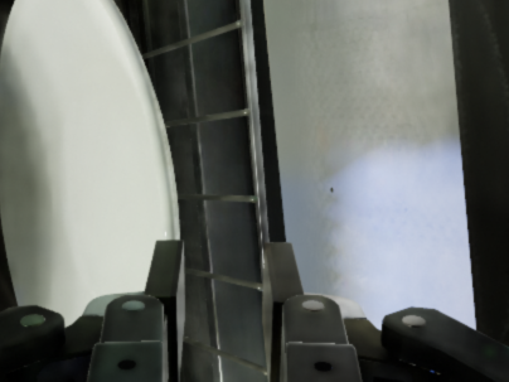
Expressed in the hand's own frame, the displacement to the spot at [88, 1] is 1.8 inches to the left, 2.6 inches up and 3.4 inches forward.
Along the tool axis, the spot at [74, 198] sits beyond the tool tip by 4.7 inches.
Aligning the TCP with the spot at [74, 198] requires a shift to the left.
Aligning the TCP with the spot at [263, 198] requires a shift to the right.
For the fingertips to be even with the spot at [263, 198], the arm must advance 0.8 inches.
